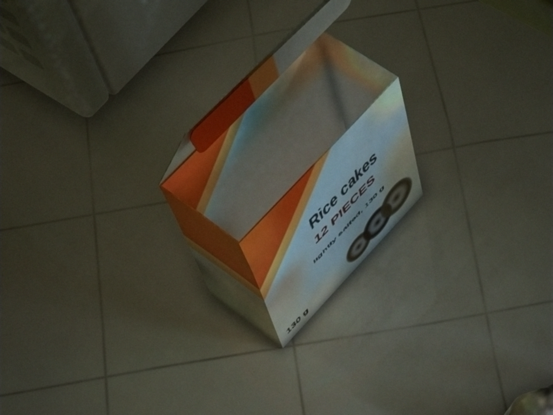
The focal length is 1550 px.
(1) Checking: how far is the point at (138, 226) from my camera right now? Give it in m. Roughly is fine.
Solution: 0.92 m
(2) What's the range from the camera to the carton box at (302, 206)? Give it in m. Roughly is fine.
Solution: 0.79 m
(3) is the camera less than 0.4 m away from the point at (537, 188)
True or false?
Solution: false
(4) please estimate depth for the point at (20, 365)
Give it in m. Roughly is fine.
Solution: 0.89 m
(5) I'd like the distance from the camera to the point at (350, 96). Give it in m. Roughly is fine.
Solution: 0.86 m
